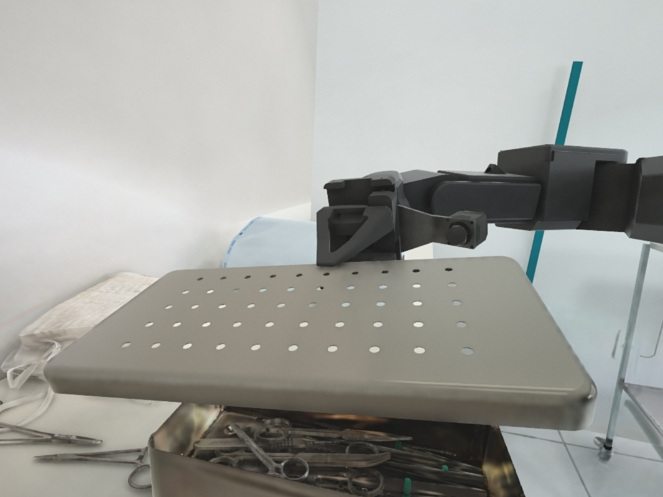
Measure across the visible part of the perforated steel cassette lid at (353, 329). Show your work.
True span: about 25.7 cm
Edge pixels: (113, 312), (571, 345)
Span in pixels = sqrt((571 - 113)^2 + (345 - 312)^2) = 459 px
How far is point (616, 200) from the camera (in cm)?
44.9
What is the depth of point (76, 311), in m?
0.469
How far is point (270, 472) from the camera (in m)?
0.286
